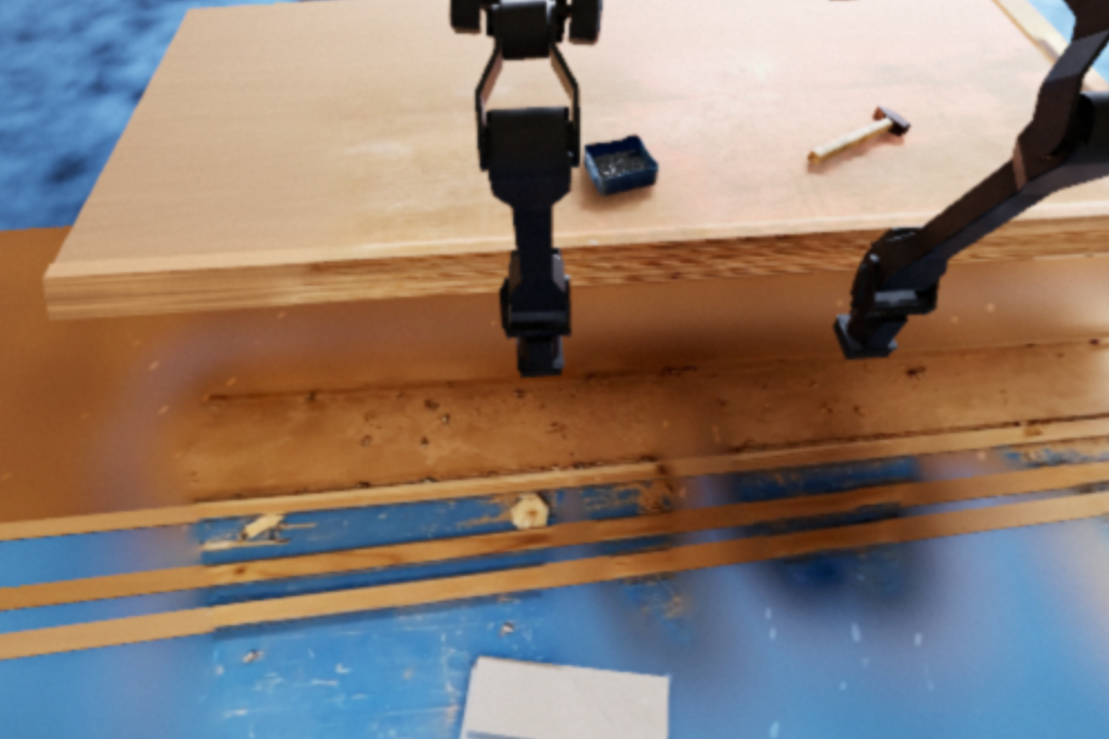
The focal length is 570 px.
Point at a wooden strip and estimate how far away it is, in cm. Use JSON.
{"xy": [81, 635], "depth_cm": 95.5}
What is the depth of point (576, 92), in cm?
45.0
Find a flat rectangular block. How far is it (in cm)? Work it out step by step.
Location: (621, 704)
Opposite edges: (473, 694), (666, 718)
Size in the image = √((666 - 473)² + (718 - 694)²) = 194 px
Physical size ≈ 29.4 cm
Depth = focal length × physical size / size in the image = 570 × 29.4 / 194 = 86.4 cm
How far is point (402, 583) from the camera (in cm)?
97.3
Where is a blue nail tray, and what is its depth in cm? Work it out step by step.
Location: (612, 188)
Opposite edges: (588, 171), (653, 157)
Size in the image = √((653 - 588)² + (171 - 157)²) = 66 px
Physical size ≈ 11.9 cm
Depth = focal length × physical size / size in the image = 570 × 11.9 / 66 = 102.8 cm
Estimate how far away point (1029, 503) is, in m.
0.995
